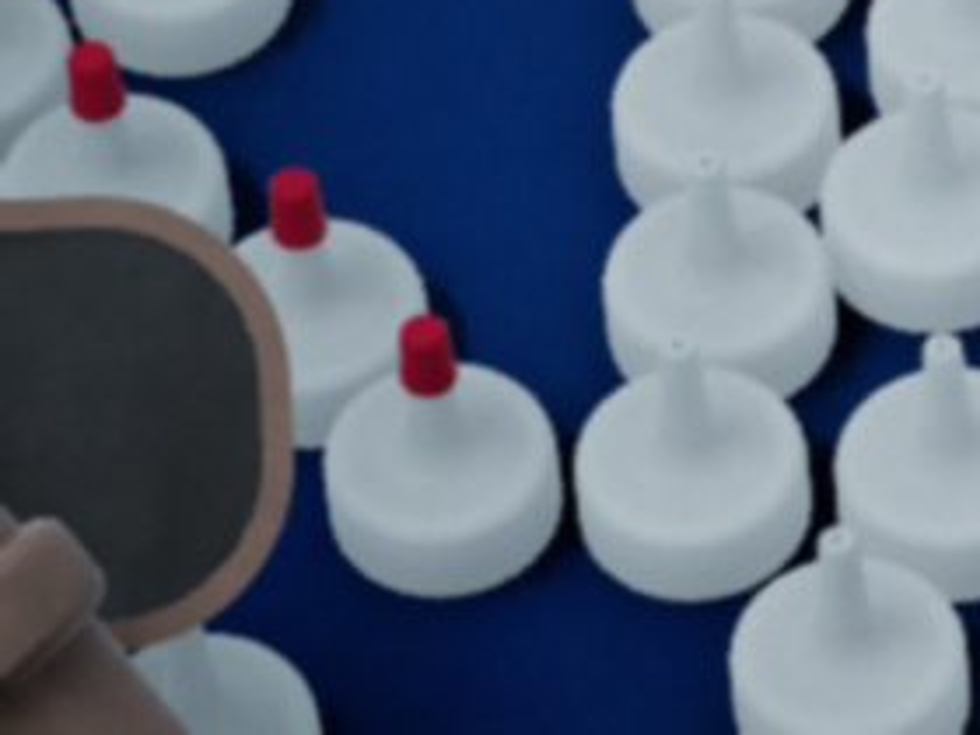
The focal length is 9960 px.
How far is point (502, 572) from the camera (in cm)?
141.2
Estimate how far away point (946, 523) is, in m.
1.402
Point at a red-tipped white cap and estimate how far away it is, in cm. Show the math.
Location: (456, 495)
Endpoints: (326, 495), (559, 469)
Apparent size = √((559 - 326)² + (495 - 469)²) = 234 px
True size ≈ 3.3 cm
Distance = focal length · true size / apparent size = 9960 · 3.3 / 234 = 140.5 cm
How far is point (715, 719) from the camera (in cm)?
139.8
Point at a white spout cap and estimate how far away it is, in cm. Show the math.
Location: (694, 449)
Endpoints: (591, 415), (793, 552)
Apparent size = √((793 - 591)² + (552 - 415)²) = 244 px
True size ≈ 3.5 cm
Distance = focal length · true size / apparent size = 9960 · 3.5 / 244 = 142.9 cm
